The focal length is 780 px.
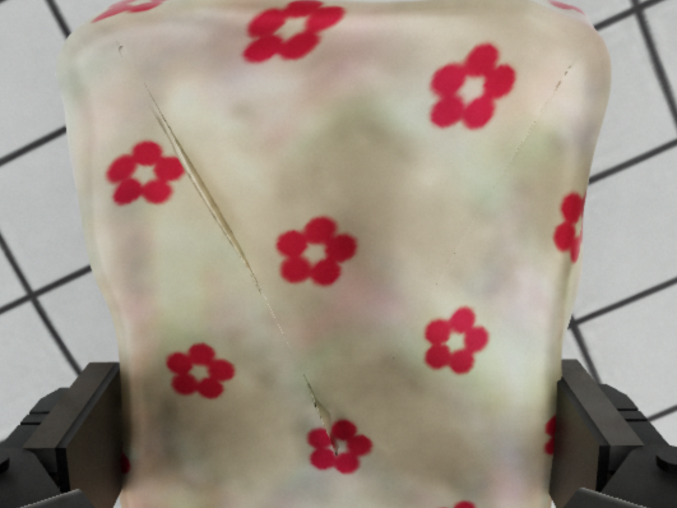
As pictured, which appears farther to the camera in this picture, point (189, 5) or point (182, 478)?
point (182, 478)

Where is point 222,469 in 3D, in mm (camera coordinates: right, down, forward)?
(-21, 39, 141)

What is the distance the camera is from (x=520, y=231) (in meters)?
0.13

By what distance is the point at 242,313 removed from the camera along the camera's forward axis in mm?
134

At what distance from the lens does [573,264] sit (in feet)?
0.44

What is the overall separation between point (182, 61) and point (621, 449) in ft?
0.29

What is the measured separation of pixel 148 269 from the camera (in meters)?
0.14

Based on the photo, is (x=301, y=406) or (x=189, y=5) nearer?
(x=189, y=5)

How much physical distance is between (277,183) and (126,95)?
0.093 ft

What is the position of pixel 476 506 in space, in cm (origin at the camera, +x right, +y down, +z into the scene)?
(2.5, 4.6, 14.1)

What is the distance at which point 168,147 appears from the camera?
128mm

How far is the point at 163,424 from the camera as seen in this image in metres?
0.14

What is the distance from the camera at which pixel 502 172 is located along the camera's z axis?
0.12m

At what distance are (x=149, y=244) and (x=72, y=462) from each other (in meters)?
0.04

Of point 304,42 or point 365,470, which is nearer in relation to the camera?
point 304,42

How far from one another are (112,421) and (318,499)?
0.04 m

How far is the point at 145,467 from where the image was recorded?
5.57 inches

